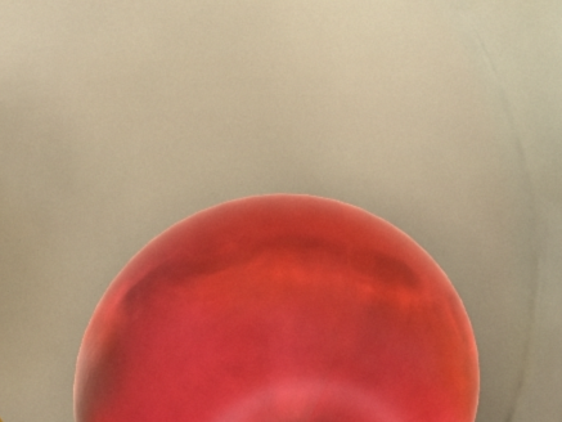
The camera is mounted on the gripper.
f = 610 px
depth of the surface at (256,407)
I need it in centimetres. 8.1
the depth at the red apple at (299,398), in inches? 3.2
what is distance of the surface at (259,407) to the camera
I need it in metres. 0.081
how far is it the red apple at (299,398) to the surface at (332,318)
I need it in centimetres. 1.2
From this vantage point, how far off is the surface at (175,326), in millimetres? 83
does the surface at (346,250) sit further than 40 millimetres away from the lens Yes.
